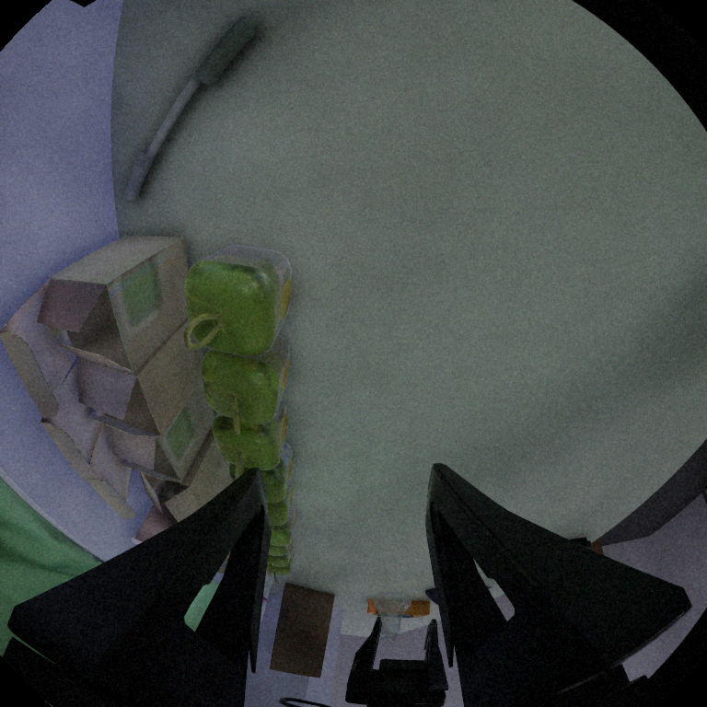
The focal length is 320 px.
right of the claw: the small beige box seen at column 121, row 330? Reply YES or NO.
NO
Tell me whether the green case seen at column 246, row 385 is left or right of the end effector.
Left
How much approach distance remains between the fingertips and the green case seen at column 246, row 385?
7.1 centimetres
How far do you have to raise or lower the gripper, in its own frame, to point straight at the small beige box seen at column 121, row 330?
3.8 centimetres up
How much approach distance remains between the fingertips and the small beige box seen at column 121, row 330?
4.8 centimetres
